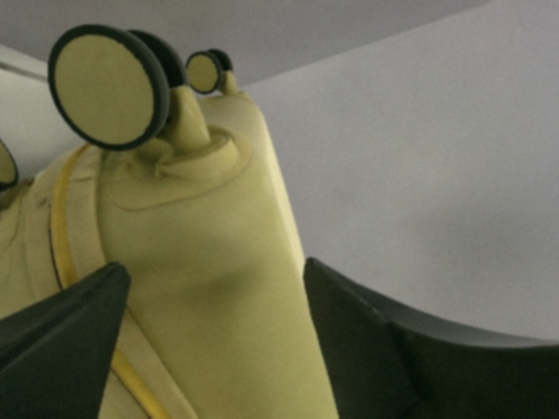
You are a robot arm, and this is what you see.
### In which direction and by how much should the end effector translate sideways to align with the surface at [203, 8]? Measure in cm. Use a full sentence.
To be in line with the surface at [203, 8], the fingertips should slide 1.1 cm to the left.

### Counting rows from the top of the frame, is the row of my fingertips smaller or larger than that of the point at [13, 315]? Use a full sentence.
The row number is smaller for the fingertips.

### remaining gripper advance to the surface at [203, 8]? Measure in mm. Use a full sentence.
The gripper's remaining advance to be level with the surface at [203, 8] is 335 mm.

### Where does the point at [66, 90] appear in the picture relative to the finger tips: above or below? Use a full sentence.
In the picture, the point at [66, 90] is above the finger tips.

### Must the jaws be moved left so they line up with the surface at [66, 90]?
Yes.

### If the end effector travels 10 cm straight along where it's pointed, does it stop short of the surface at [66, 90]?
No.

